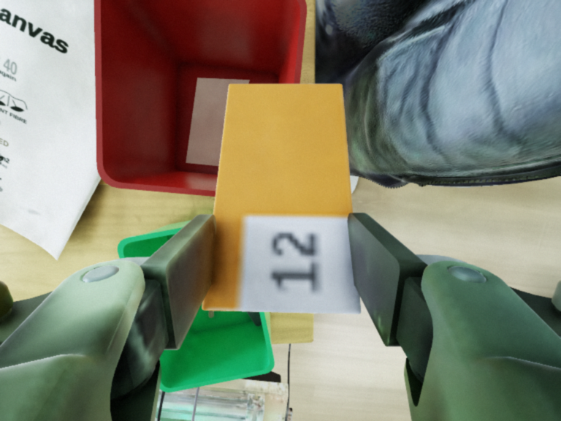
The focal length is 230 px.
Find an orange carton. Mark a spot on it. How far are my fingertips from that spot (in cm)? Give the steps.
Where the fingertips would meet: pixel (281, 237), depth ≈ 8.8 cm
Orange carton: pixel (288, 172), depth ≈ 9.1 cm
Forward = object depth - fingertip depth = 9.1 - 8.8 = 0.3 cm
Right of the fingertips ≈ 0.3 cm
Down from the fingertips ≈ -2.5 cm
Distance = √(forward² + right² + down²) = √(0.3² + 0.3² + (-2.5)²) = 2.5 cm
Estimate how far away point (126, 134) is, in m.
0.17
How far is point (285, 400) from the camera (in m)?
0.53
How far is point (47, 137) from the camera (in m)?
0.24
